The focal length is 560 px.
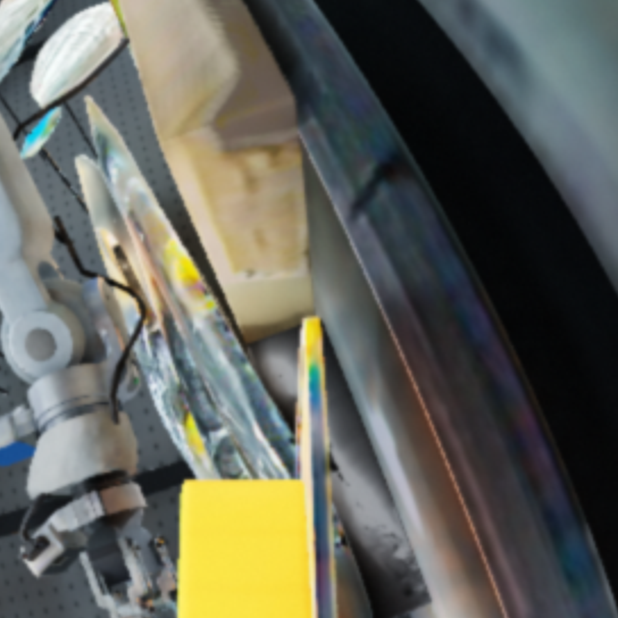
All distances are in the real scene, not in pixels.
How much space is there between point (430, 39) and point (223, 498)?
34.5 centimetres

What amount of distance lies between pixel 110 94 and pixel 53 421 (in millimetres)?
740

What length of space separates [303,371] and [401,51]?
0.259 m

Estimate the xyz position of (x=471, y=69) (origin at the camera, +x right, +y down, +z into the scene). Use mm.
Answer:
(117, -169, 358)

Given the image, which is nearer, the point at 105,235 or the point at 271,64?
the point at 271,64

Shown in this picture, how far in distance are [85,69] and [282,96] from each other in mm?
491

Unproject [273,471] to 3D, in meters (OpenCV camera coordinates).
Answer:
(-0.026, 0.123, 0.407)

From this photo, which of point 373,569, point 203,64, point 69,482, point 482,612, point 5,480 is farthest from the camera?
point 5,480

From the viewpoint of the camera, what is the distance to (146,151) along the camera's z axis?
2.842 ft

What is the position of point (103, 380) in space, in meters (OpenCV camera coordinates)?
(-0.158, 0.055, 0.405)

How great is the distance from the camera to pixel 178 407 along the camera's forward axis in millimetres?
536

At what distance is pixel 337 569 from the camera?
37.3cm

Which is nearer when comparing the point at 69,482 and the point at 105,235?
the point at 69,482

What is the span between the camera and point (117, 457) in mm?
380

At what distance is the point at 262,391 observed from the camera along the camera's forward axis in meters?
0.428

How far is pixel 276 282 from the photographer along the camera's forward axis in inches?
16.13

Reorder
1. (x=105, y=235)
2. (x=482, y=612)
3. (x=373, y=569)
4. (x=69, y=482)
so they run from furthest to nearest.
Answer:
(x=105, y=235) > (x=373, y=569) > (x=69, y=482) > (x=482, y=612)

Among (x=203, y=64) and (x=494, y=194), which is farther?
(x=494, y=194)

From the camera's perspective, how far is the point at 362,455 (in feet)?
1.375

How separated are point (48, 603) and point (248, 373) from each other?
19.44 inches

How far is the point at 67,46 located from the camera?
62.9 cm

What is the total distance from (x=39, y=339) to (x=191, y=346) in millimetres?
126

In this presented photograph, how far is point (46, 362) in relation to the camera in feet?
1.299
